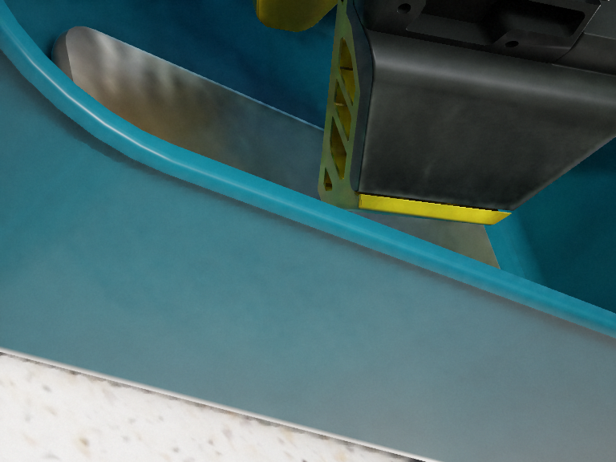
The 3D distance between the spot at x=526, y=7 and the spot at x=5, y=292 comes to 108 mm.
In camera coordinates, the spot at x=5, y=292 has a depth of 270 mm.
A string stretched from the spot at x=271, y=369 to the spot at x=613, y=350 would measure 70 mm.
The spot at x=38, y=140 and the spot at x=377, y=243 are 61 mm apart.
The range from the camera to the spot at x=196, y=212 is 261 mm.
